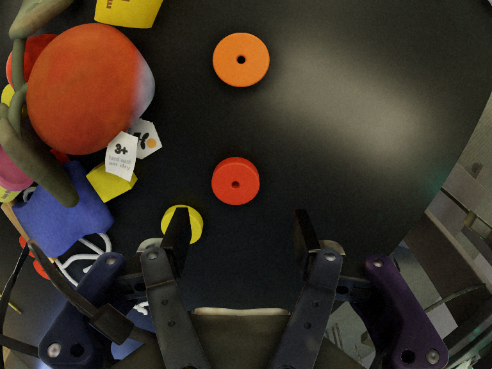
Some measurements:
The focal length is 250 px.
Q1. Please find the distance between the white cord near (70, 260) and the gripper's fingertips. (in metres) A rough figure will do. Number only.
A1. 0.21

Q2. which way in the cam pic up or down so the jaws face the point at (9, 209)
A2. down

Q3. Fingertips: closer than 0.06 meters to the point at (334, 17)?
A3. No

